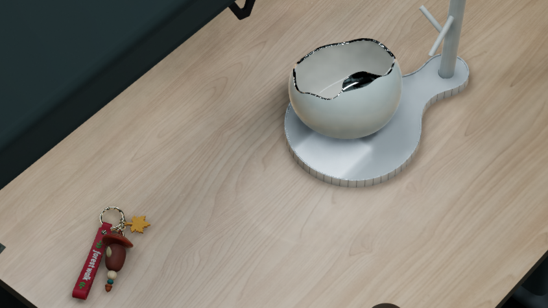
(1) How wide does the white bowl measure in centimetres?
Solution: For the white bowl, the width is 14cm.
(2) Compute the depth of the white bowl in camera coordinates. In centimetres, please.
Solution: The z-distance from the camera to the white bowl is 266cm.
